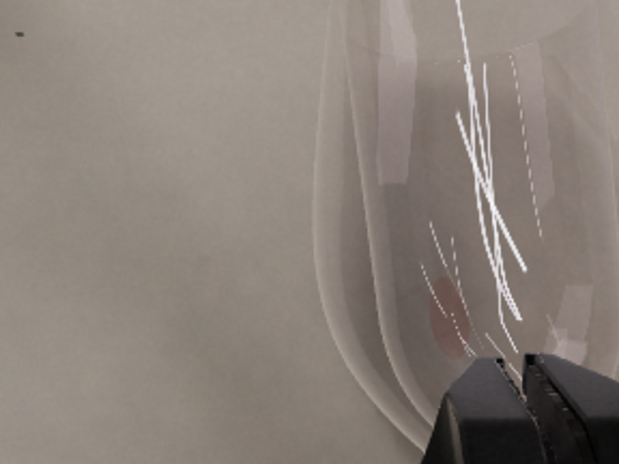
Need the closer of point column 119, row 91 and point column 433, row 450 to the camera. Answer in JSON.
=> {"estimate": "point column 433, row 450"}
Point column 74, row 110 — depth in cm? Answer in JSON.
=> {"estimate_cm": 19.1}
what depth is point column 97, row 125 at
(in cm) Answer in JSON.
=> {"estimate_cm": 19.1}
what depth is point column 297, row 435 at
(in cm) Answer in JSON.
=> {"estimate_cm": 18.4}
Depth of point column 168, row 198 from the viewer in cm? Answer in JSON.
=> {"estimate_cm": 19.0}
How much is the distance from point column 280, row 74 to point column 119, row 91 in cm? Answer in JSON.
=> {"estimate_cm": 3.6}
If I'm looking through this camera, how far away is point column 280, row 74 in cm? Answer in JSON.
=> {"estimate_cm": 20.3}
